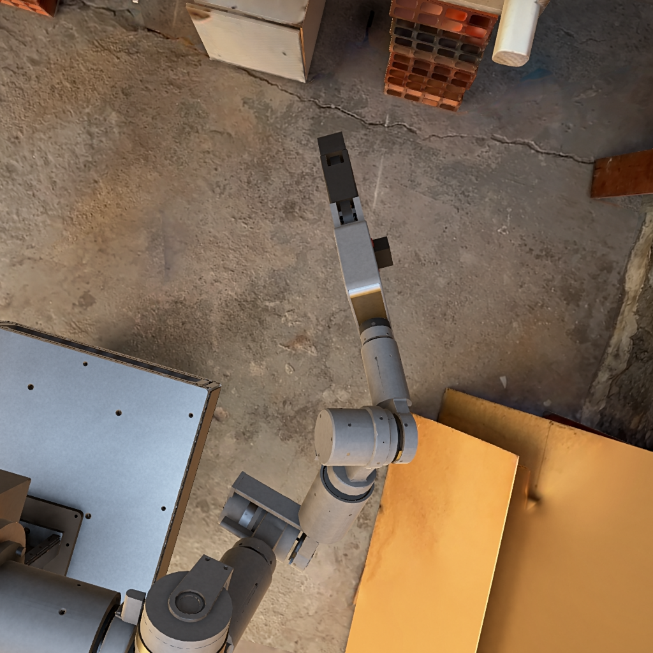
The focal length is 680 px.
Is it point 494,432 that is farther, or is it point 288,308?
point 288,308

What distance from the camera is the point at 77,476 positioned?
1382 millimetres

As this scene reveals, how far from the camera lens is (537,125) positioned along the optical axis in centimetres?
179.9

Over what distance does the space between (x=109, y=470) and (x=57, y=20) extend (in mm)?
1228

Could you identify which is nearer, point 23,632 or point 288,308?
point 23,632

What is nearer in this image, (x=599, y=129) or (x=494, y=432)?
(x=494, y=432)

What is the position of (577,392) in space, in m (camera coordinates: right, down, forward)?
(0.668, 0.176, 1.805)

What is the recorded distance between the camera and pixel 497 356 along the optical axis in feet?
5.937

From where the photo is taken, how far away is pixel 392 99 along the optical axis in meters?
1.802

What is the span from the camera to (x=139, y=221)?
1815 mm

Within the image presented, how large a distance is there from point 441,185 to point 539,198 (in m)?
0.261

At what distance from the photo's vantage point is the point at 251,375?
1.821 meters

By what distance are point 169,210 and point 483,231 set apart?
0.837m

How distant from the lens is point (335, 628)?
181.4cm

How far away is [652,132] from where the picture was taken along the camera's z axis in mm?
1798

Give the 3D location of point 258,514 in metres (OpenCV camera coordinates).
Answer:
(-0.095, 0.263, 0.950)

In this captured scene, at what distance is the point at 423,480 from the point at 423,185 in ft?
2.509
